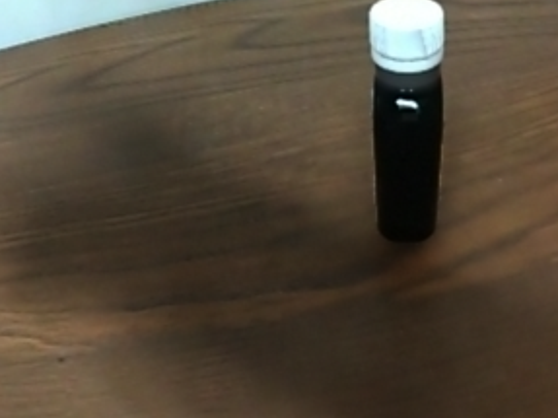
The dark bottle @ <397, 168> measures 1 inch across.
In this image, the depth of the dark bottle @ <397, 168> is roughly 10 inches.
